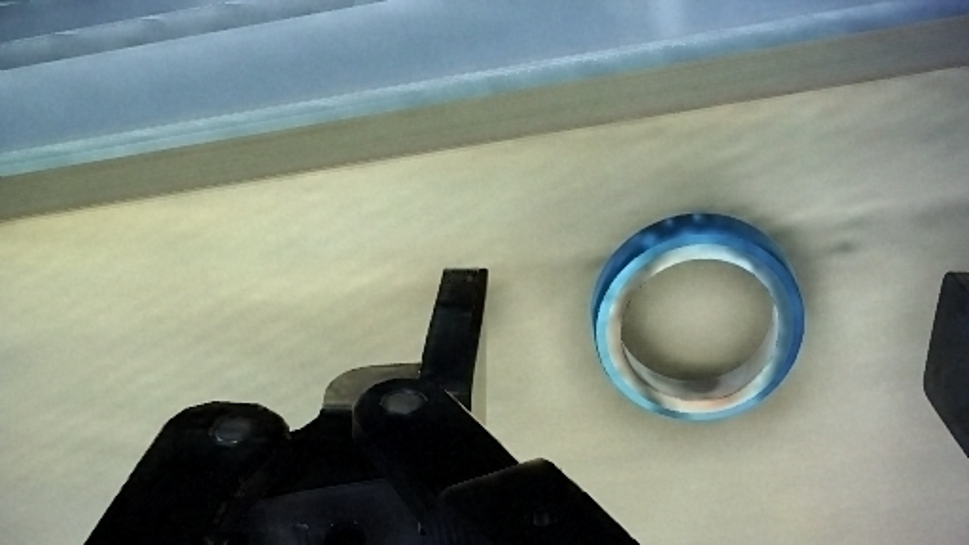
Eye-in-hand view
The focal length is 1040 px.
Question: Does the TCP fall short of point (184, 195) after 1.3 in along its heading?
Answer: no

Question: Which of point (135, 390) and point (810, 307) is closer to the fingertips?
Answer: point (810, 307)

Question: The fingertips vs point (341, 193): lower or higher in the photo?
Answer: In the photo, the fingertips appear lower than point (341, 193).

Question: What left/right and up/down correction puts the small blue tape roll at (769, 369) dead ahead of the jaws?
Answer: 0.6 in to the right and 0.7 in down should do it.

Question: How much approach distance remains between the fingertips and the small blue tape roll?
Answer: The small blue tape roll: 0.3 in.

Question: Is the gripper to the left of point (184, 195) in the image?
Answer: no

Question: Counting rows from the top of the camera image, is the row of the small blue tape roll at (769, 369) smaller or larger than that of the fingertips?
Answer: The row number is larger for the small blue tape roll at (769, 369).

